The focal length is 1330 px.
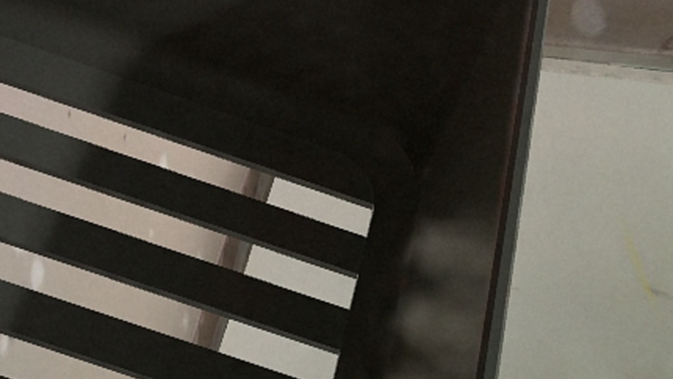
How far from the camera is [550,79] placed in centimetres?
69.6

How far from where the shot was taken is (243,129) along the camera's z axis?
226mm

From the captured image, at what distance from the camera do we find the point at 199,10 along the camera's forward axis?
219 mm

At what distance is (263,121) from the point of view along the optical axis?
0.228 meters

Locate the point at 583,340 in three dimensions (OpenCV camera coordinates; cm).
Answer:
(10.8, 6.6, 59.0)

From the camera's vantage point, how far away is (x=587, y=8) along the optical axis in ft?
2.496

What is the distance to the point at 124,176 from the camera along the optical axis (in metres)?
0.214

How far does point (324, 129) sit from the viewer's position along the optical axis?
230 millimetres

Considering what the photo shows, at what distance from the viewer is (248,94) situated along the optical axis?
229 mm

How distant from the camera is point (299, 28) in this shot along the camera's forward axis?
0.217 meters
